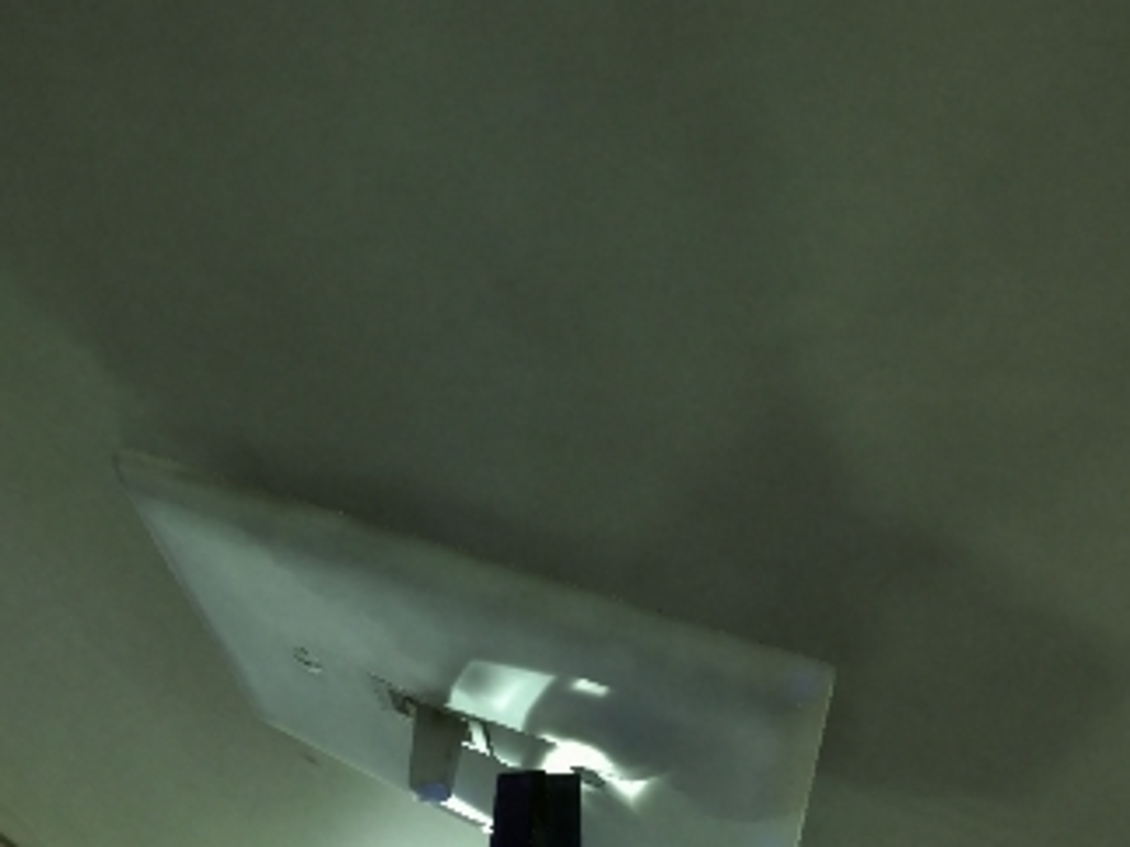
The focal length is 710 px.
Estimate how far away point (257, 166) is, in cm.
7.6
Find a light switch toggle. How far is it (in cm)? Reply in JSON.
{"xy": [425, 764], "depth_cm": 11.4}
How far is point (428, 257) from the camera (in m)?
0.073
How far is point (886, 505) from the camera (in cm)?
6.6
